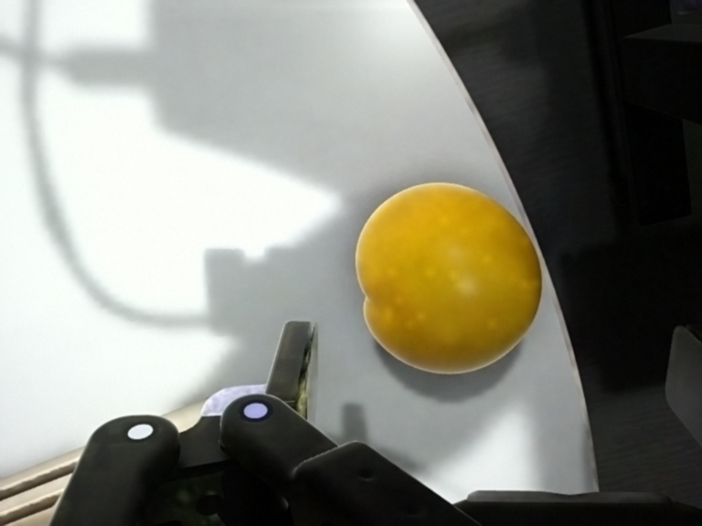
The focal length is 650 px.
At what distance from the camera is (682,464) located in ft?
3.724

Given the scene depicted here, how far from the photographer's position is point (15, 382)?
0.261m

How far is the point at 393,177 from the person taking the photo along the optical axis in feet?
0.753

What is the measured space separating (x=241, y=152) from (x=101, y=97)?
50mm

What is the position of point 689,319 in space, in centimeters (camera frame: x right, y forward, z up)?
(54.1, 104.5, -9.0)

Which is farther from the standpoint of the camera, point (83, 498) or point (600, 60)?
point (600, 60)

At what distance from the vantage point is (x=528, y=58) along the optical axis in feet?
3.027

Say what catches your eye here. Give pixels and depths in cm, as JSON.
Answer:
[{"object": "orange yellow fruit", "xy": [457, 302], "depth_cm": 18.8}]

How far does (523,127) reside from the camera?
954mm

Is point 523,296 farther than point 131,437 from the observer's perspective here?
Yes

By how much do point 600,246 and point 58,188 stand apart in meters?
0.918

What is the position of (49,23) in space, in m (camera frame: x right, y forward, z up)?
(-0.099, 0.215, 0.079)

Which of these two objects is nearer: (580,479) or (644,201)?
(580,479)

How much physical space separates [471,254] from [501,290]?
14 mm

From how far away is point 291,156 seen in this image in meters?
0.228

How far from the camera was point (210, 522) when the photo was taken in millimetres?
112

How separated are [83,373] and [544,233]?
853 mm

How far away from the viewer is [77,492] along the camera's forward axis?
9.3cm
